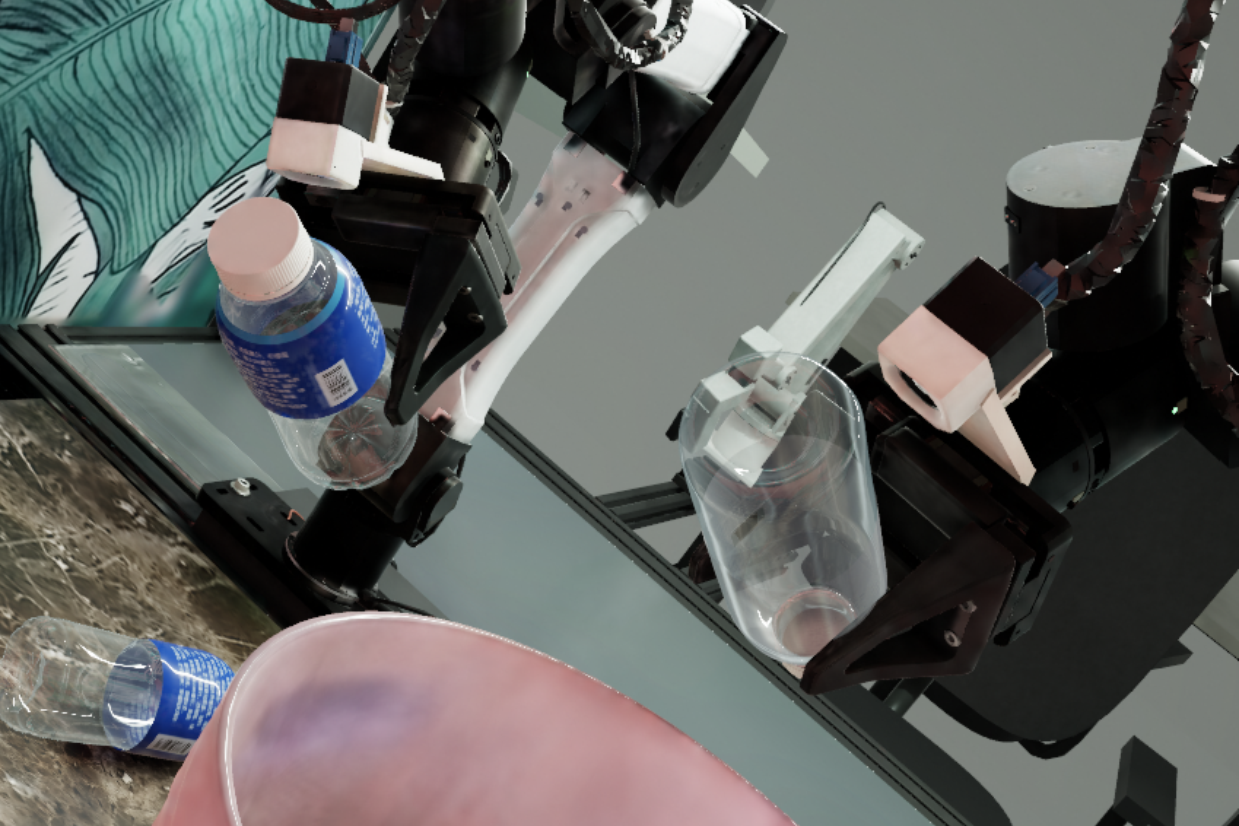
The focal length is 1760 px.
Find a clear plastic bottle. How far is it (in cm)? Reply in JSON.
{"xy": [278, 349], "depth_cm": 68.7}
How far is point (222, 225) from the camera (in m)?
0.67
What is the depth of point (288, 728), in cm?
54.4
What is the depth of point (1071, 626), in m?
2.46
